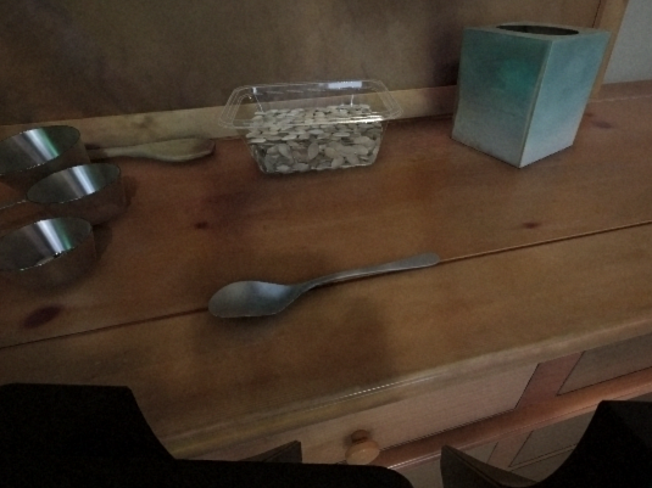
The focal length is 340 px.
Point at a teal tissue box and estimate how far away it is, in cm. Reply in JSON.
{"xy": [528, 121], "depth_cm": 36.1}
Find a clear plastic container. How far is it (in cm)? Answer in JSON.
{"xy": [277, 132], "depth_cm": 34.6}
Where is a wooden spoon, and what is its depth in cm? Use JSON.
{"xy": [195, 151], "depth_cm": 42.7}
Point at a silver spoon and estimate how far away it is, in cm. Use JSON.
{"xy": [268, 299], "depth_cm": 23.7}
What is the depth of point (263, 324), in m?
0.223
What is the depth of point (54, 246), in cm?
27.3
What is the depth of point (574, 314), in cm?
22.8
